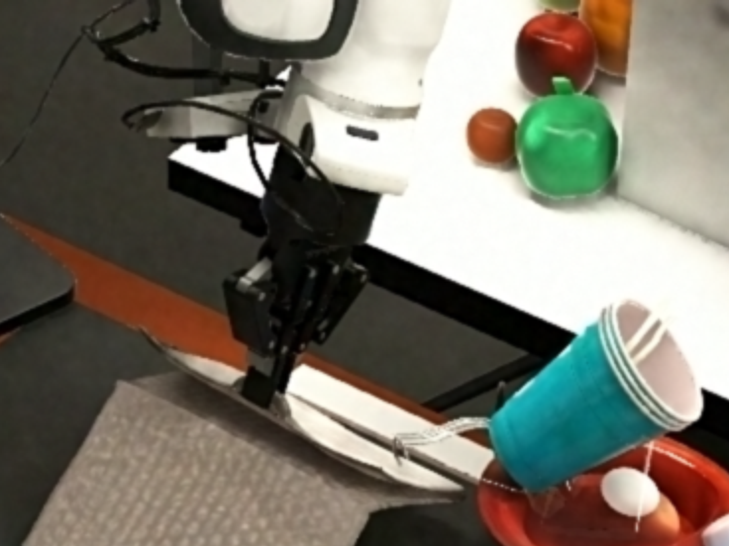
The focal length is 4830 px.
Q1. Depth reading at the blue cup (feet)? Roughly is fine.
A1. 11 ft

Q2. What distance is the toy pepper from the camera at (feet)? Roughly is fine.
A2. 12 ft

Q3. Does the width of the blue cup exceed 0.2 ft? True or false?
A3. True

